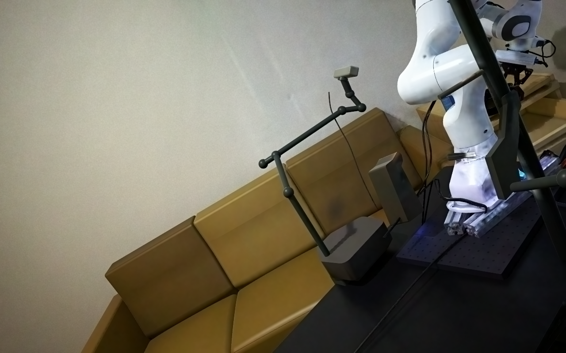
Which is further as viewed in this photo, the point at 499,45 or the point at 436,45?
the point at 499,45

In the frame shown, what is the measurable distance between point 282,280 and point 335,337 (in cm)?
98.4

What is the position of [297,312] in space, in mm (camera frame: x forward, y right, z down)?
(1792, 60, 574)

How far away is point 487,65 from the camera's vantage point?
768 millimetres

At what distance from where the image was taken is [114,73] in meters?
2.137

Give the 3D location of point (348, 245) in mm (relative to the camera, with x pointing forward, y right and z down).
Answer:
(1244, 192, 202)

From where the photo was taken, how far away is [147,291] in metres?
2.313

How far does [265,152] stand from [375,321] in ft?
4.518

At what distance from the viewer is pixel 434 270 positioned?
1.101m

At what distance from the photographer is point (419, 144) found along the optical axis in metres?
1.962

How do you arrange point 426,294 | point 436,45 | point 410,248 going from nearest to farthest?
point 426,294, point 436,45, point 410,248

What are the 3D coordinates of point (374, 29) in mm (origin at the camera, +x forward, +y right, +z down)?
(2159, 465, -746)

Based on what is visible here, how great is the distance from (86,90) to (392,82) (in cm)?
157.1

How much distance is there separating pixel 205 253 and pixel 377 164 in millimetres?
1350

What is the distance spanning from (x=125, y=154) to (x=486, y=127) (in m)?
1.785

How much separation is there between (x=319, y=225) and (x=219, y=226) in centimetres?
52.4

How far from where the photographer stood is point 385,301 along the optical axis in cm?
109.9

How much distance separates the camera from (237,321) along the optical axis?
198.2 cm

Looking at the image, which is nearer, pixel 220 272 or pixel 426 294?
pixel 426 294

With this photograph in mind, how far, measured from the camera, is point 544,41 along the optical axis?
1.549 metres

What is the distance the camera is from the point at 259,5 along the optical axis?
2.091 metres

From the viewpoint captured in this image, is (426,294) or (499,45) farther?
(499,45)

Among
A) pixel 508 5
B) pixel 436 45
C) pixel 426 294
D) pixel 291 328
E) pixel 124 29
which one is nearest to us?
pixel 426 294
